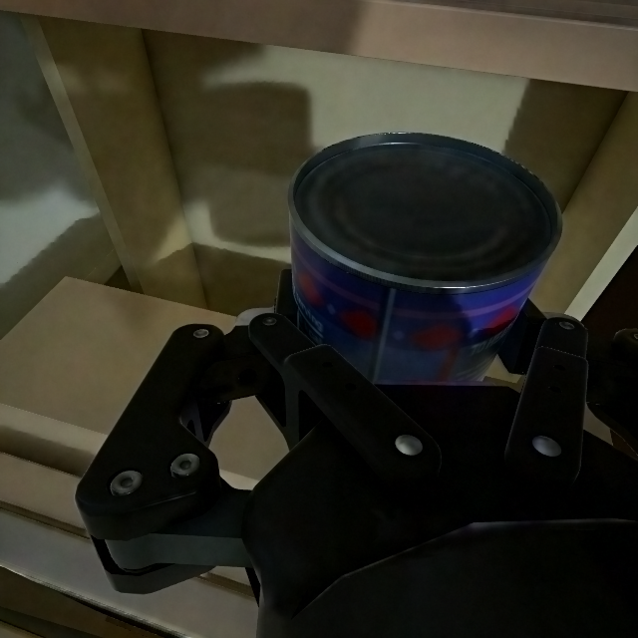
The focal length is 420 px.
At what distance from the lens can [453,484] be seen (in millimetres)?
76

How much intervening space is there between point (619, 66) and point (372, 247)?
0.120 m

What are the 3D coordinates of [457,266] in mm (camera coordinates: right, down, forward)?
(33, -13, 102)

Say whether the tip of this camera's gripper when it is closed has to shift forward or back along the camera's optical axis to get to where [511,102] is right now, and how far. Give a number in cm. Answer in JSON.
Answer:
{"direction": "forward", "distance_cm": 8.6}

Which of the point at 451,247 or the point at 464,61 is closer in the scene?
the point at 451,247

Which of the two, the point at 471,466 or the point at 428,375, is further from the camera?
the point at 428,375

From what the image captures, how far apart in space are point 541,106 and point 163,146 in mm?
273

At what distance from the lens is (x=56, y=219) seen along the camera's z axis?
41.0 centimetres

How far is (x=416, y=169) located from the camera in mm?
133

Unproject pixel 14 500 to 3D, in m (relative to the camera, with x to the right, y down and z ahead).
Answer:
(-0.153, 0.092, 0.214)

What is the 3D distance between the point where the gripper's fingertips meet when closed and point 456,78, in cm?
16.6

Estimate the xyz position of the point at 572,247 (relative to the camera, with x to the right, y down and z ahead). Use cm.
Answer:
(16.0, -4.5, 26.8)

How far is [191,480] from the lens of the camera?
7.4 centimetres

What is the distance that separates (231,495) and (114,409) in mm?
199

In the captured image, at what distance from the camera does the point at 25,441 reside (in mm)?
244

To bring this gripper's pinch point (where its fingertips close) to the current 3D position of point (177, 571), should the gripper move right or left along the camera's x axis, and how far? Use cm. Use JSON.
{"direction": "left", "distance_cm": 5.5}

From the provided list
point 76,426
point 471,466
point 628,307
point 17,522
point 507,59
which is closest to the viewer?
point 471,466

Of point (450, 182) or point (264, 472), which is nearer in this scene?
point (450, 182)

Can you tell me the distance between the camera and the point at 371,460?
7.7 centimetres

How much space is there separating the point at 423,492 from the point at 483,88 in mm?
263

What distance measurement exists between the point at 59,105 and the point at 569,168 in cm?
31.8

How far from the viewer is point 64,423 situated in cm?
24.3

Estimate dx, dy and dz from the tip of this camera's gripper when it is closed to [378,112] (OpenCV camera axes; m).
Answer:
(0.012, -0.124, 0.112)

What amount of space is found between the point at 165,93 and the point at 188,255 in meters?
0.151

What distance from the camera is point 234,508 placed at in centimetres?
7.8

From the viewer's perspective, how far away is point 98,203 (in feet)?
0.980

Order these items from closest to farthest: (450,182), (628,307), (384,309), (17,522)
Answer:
(384,309)
(450,182)
(17,522)
(628,307)
